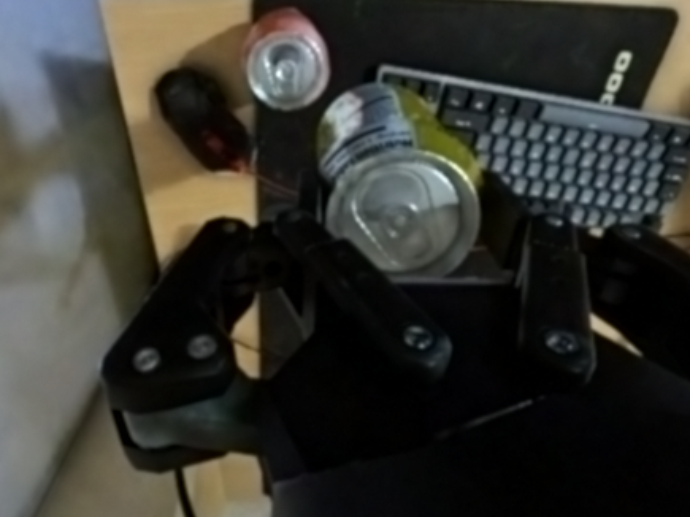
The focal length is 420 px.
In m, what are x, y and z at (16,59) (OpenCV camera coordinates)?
(-0.590, -0.357, 0.655)

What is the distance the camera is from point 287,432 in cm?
6.9

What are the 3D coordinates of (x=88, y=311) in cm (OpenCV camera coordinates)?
(-60.2, 11.5, 93.6)

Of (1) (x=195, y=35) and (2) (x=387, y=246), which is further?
(1) (x=195, y=35)

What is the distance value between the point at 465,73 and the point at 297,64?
0.20m

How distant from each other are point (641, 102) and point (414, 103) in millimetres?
395

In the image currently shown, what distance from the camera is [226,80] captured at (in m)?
0.39

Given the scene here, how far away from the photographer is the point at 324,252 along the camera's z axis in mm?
98

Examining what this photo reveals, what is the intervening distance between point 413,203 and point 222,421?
100 mm

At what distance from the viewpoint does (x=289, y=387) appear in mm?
76

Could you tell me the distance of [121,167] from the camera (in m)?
1.07

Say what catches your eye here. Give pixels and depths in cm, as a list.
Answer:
- black computer mouse (207, 110): 37.4 cm
- red soda can (279, 56): 28.4 cm

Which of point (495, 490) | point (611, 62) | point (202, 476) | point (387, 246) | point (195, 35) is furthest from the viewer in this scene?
point (202, 476)

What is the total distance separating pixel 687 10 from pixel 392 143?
1.469 feet

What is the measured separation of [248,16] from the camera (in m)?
0.36

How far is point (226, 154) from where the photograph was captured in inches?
15.98

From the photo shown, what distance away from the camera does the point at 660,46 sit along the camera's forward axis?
0.41m

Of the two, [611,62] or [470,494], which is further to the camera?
[611,62]
